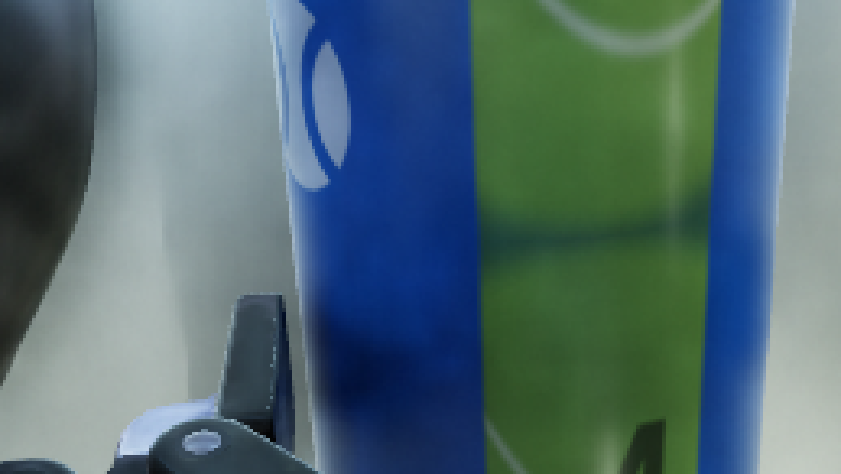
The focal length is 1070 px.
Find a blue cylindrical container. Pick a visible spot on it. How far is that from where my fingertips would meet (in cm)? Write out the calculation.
Where the fingertips would meet: pixel (557, 301), depth ≈ 17.1 cm
Blue cylindrical container: pixel (589, 345), depth ≈ 13.0 cm
Ahead = object depth - fingertip depth = 13.0 - 17.1 = -4.1 cm
Right of the fingertips ≈ -0.5 cm
Down from the fingertips ≈ 0.3 cm
Straight-line distance = sqrt(ahead^2 + right^2 + down^2) = sqrt((-4.1)^2 + (-0.5)^2 + 0.3^2) = 4.1 cm
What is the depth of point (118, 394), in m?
0.216
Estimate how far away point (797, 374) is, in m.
0.211
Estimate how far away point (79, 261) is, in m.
0.205
